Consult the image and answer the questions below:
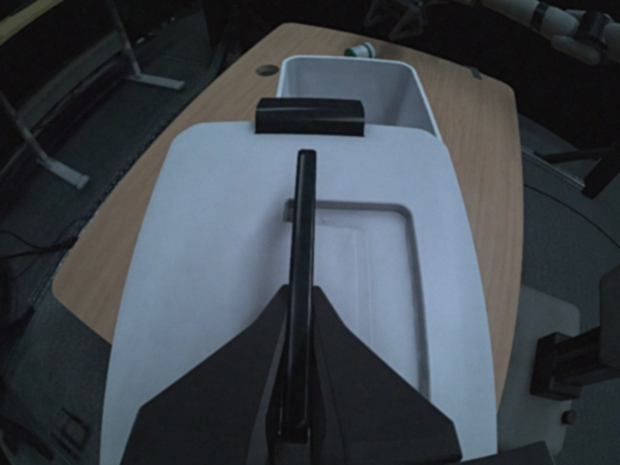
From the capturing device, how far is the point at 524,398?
0.602 meters

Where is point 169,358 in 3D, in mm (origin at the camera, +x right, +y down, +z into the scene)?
(-59, 53, 119)

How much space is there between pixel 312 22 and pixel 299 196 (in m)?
1.767

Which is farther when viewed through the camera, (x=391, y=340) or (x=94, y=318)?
(x=94, y=318)

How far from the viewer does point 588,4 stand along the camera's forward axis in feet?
2.199

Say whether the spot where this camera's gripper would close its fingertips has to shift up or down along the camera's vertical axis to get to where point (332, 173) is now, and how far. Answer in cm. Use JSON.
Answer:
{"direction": "up", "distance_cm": 5.5}

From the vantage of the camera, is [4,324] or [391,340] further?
[4,324]

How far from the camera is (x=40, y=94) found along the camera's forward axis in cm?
104.0

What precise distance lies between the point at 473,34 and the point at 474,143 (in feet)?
3.643

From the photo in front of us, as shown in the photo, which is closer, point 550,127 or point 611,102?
point 611,102

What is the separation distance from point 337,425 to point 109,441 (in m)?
0.121

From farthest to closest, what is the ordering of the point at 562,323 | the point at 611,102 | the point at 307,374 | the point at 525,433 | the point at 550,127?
the point at 550,127 → the point at 611,102 → the point at 562,323 → the point at 525,433 → the point at 307,374

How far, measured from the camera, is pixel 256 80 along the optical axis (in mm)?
563

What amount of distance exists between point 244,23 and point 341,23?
51.4 centimetres

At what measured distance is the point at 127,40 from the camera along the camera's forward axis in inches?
53.25

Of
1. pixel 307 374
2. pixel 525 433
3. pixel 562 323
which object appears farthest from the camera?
pixel 562 323

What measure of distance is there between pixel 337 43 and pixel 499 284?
0.605m

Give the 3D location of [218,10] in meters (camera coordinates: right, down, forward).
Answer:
(-0.507, -1.227, 1.418)

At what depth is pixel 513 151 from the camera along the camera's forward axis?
19.07 inches

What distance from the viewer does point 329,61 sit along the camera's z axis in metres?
0.382

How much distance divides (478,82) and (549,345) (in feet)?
2.168

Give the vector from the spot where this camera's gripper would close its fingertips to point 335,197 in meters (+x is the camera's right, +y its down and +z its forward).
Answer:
(0.016, -0.042, 0.044)

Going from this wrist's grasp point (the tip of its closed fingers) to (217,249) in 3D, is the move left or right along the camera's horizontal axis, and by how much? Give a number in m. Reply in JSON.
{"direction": "left", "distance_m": 0.040}

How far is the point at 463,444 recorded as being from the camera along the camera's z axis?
0.330ft

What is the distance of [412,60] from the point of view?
61.9cm

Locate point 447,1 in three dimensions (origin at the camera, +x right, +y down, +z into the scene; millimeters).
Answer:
(296, -497, 514)

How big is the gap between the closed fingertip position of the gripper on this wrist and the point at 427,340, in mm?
58
